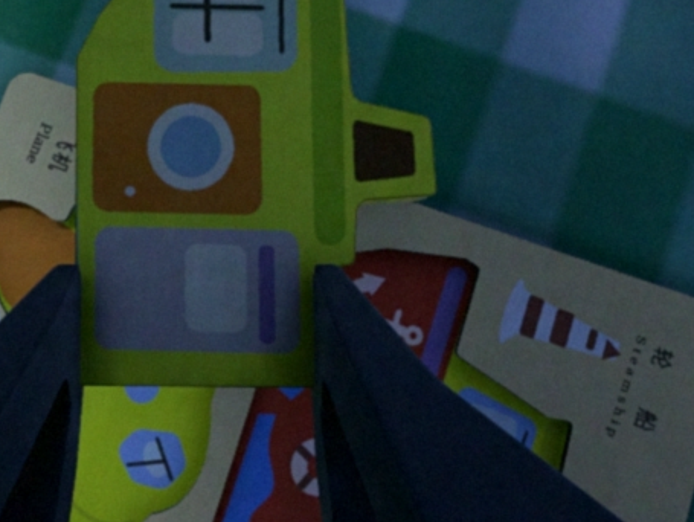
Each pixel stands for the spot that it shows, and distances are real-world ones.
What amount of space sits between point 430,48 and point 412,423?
0.166 metres

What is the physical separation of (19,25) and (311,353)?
0.143 m

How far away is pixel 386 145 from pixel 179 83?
1.12 inches

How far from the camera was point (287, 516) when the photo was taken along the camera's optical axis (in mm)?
220

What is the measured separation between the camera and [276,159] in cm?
12.4

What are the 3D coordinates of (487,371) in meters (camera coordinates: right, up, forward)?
(0.031, -0.024, 0.224)

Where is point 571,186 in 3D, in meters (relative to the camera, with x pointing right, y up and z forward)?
(0.053, 0.018, 0.236)

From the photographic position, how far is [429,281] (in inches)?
8.95

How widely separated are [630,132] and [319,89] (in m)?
0.134

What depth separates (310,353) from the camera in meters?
0.124

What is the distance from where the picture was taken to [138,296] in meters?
0.121

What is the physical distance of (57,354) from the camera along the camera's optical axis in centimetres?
10.3

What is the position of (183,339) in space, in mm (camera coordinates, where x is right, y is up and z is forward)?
(-21, -10, 122)

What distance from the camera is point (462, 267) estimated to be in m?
0.229

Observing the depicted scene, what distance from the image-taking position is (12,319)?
9.9 cm

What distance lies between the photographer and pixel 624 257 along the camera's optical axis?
0.774 feet
